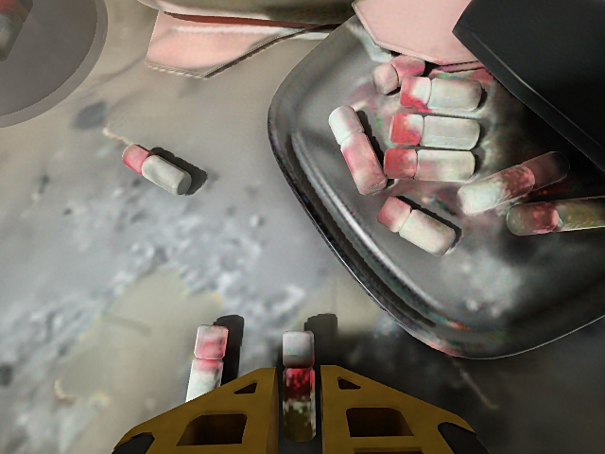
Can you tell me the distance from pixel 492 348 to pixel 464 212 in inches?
1.36

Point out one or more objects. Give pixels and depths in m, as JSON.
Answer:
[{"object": "small cylinder", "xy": [587, 213], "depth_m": 0.086}]

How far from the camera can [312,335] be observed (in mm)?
91

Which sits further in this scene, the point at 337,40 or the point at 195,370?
the point at 337,40

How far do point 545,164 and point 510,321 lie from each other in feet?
0.137

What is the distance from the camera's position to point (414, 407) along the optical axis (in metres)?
0.067

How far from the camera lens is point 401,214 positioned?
0.290 feet

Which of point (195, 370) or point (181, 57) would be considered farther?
point (181, 57)

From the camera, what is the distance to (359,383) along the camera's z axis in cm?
7.7

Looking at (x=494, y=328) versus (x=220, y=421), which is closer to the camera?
(x=220, y=421)

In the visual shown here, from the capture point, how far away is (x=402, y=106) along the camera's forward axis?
0.344ft

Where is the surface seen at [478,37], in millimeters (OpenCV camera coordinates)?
(48, -52, 95)

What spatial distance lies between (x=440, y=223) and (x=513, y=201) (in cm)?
2.5

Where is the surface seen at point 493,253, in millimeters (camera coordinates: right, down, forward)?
(51, 7, 93)

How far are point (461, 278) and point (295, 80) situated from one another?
0.252 ft

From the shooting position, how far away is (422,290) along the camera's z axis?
9.3 cm

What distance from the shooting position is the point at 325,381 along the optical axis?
0.078 meters

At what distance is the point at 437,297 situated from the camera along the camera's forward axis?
0.093m
